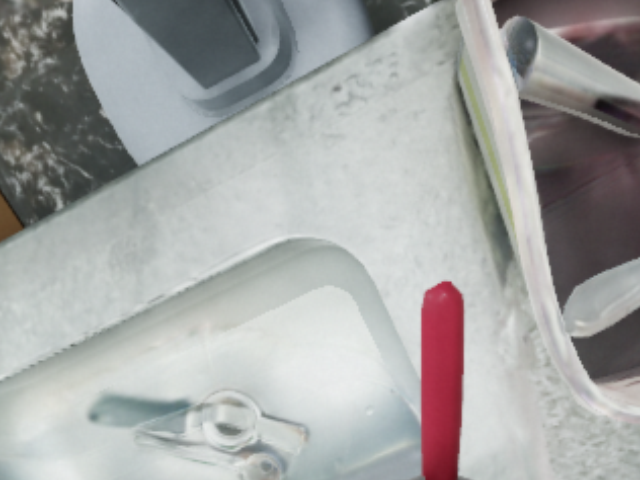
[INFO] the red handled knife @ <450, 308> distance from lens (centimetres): 19.1
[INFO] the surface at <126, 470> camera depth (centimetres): 68.9
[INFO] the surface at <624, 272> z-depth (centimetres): 22.2
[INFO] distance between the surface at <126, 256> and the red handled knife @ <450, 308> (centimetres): 36.9
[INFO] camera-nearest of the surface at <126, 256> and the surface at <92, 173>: surface at <126, 256>
